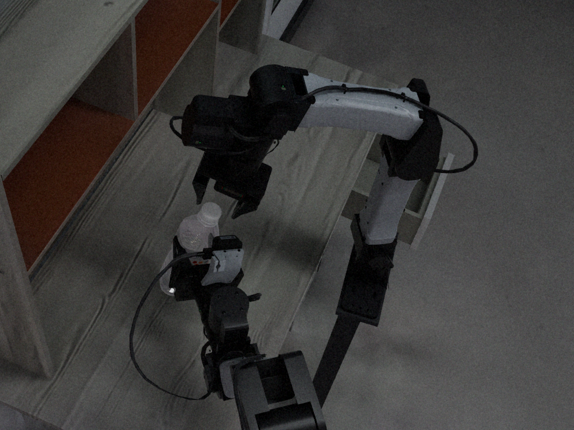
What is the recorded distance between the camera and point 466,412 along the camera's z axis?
2.181 meters

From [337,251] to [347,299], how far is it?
3.139 feet

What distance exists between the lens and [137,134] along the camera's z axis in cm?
165.5

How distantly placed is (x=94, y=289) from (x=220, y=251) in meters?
0.336

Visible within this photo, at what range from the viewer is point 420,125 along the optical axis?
1.129 meters

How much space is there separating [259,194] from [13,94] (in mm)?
374

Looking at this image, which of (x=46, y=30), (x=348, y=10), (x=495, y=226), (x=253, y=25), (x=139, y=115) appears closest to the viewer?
(x=46, y=30)

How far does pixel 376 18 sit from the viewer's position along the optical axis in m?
3.054

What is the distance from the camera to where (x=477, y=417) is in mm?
2178

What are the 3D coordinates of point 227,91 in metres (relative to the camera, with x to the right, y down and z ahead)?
(-0.130, -0.270, 1.757)

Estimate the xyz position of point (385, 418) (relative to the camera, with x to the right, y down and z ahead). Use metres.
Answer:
(0.263, 0.542, 2.141)

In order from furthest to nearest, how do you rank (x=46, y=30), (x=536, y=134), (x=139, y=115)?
(x=536, y=134) → (x=139, y=115) → (x=46, y=30)

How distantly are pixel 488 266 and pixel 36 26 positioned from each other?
1765 mm

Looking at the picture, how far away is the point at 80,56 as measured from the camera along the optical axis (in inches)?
39.60

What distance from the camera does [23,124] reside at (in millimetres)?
934

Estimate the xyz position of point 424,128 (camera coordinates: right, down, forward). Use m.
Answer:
(0.191, -0.121, 1.120)

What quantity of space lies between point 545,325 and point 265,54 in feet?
3.913

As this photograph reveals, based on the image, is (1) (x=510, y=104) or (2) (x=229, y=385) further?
(1) (x=510, y=104)

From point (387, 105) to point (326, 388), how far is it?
100.1cm

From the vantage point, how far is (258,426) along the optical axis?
95.0 cm

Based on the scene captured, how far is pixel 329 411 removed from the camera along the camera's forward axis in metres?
2.131

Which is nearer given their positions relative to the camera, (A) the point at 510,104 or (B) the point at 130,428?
(B) the point at 130,428

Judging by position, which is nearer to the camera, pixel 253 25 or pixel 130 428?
pixel 130 428
